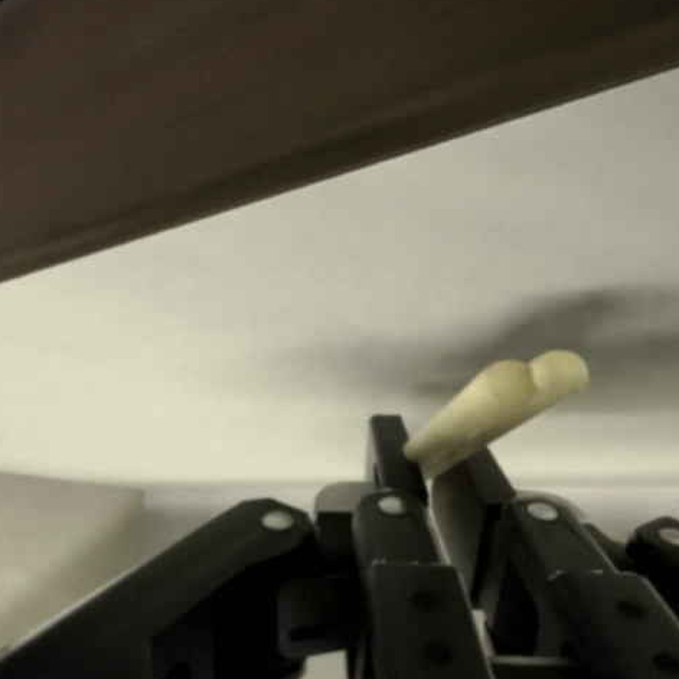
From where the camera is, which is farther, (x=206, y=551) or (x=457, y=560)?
(x=457, y=560)

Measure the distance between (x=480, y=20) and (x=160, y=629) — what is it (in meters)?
0.07

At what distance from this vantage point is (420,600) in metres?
0.09

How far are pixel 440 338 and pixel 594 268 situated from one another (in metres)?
0.04

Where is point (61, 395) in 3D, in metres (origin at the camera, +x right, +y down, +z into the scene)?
(-0.074, 0.015, 0.204)

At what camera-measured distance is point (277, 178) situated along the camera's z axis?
0.08m

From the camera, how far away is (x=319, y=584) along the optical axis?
0.12 metres

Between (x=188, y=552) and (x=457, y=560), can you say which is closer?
(x=188, y=552)

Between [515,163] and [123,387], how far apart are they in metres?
0.14

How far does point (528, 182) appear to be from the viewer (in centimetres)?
7.8

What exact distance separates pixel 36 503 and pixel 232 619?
1.318 ft

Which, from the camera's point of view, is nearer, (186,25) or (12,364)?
(186,25)

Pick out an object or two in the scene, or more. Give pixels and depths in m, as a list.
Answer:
- wooden sticks (492, 402): 0.094 m

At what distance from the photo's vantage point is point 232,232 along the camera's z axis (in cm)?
9.3

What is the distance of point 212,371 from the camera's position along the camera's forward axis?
167 mm

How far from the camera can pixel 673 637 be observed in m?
0.09

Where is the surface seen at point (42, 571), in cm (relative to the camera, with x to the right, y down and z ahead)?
(-18.4, 14.4, 47.7)

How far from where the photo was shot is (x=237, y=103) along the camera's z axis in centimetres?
9.0
